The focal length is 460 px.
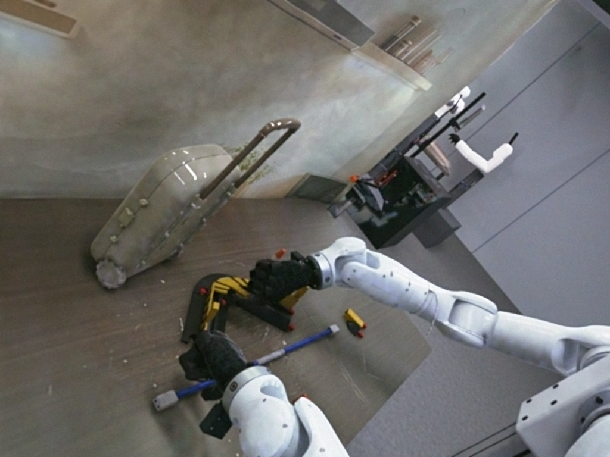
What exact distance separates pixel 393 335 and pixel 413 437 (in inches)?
53.65

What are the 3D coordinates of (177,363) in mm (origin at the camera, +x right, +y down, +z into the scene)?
(-227, 242, 830)

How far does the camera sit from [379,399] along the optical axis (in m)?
1.19

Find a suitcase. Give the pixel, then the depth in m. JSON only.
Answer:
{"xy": [160, 204], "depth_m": 0.737}

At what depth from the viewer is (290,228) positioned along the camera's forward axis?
4.852ft

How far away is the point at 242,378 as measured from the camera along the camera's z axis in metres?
0.62

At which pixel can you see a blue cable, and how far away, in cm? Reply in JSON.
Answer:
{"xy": [167, 398], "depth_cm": 74.6}

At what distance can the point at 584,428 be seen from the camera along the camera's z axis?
596 millimetres

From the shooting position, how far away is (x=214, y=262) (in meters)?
1.09

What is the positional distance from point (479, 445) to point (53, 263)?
78.4 centimetres

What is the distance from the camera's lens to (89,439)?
25.28 inches

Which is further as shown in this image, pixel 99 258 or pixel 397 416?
pixel 397 416

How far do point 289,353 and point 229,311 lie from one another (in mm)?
174

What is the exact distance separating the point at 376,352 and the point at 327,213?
614 mm

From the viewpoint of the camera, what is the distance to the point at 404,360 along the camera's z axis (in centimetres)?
142.2

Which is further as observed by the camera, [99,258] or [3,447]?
[99,258]

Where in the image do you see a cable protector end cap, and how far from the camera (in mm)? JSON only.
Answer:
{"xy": [355, 325], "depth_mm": 1323}

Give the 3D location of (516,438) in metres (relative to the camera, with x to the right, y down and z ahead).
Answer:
(0.322, 0.319, 0.707)

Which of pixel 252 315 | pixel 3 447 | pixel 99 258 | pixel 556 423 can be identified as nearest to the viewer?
pixel 3 447

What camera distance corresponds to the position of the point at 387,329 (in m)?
1.48
